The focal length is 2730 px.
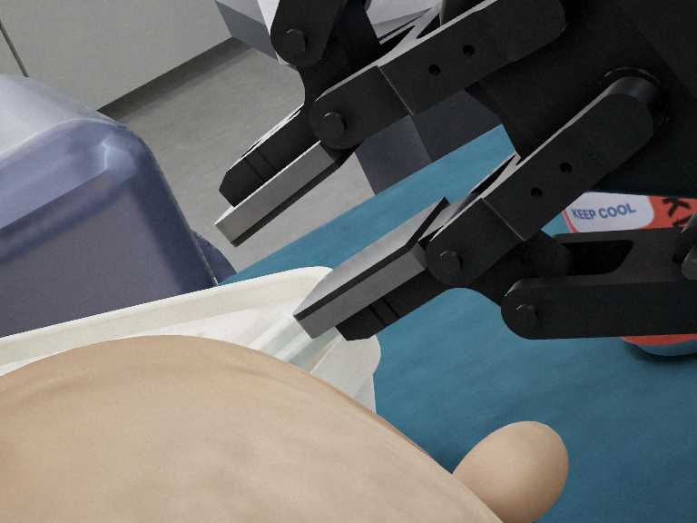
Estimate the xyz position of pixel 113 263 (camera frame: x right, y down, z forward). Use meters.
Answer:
(-0.091, 0.001, 1.062)

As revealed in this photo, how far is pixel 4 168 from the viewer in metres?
1.059

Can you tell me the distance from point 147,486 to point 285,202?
0.290 meters

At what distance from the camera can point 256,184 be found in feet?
1.886

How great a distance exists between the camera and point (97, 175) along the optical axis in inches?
41.58

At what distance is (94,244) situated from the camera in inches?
41.66

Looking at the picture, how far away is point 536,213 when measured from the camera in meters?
0.537

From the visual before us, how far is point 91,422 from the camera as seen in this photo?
0.292m

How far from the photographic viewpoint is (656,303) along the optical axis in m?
0.542

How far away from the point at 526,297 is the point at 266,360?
0.238 m

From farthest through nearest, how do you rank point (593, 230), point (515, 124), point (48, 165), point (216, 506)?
point (48, 165)
point (593, 230)
point (515, 124)
point (216, 506)

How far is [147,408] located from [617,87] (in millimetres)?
239

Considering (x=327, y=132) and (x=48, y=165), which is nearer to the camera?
(x=327, y=132)

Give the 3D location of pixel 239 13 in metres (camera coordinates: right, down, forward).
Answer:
(-0.047, -0.108, 1.182)

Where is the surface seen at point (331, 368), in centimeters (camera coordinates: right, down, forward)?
(-0.4, 2.4, 62.2)

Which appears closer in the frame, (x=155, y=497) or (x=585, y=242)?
(x=155, y=497)

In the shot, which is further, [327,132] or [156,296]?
[156,296]

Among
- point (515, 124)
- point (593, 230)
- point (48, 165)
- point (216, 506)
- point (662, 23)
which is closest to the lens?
point (216, 506)

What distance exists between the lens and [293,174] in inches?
22.22

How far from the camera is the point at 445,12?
0.533 meters

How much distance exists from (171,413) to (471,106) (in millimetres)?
757

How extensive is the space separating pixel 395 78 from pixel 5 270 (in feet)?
1.749

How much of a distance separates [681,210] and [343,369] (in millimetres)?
99
